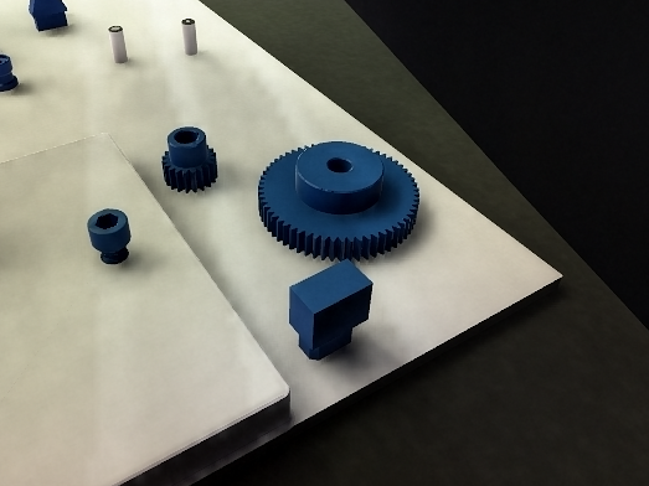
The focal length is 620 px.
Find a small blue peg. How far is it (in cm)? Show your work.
Location: (107, 226)
Edges: (104, 209), (117, 263)
Size in pixels = √((117 − 104)² + (263 − 209)²) = 56 px
Physical size ≈ 1.8 cm
Depth = focal length × physical size ÷ size in pixels = 620 × 1.8 ÷ 56 = 19.9 cm
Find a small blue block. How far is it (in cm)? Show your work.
Location: (49, 3)
Edges: (28, 9), (63, 2)
Size in pixels = √((63 − 28)² + (9 − 2)²) = 36 px
Physical size ≈ 2.0 cm
Depth = focal length × physical size ÷ size in pixels = 620 × 2.0 ÷ 36 = 34.4 cm
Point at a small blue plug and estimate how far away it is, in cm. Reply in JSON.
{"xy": [3, 62], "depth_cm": 31.3}
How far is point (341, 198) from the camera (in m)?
0.223
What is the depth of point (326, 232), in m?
0.220
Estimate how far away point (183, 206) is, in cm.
24.7
